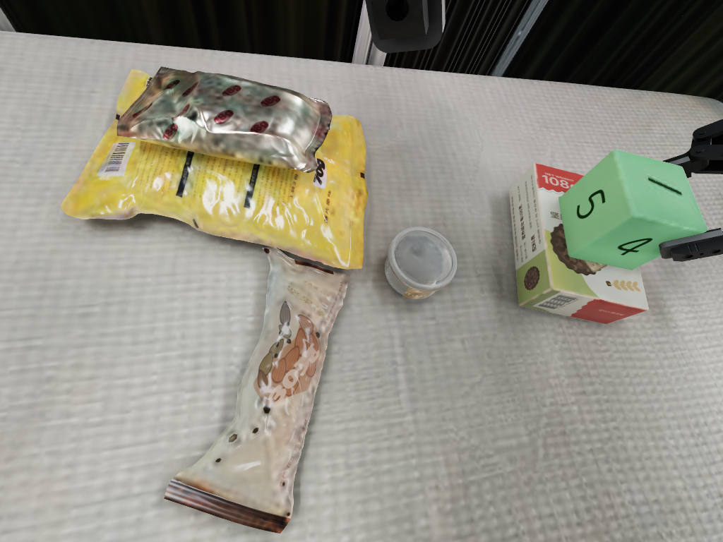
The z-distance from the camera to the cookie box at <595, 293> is 31cm.
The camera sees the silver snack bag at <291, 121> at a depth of 28cm.
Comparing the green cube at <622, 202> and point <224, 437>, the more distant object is the green cube at <622, 202>.
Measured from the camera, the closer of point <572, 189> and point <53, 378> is point <53, 378>.
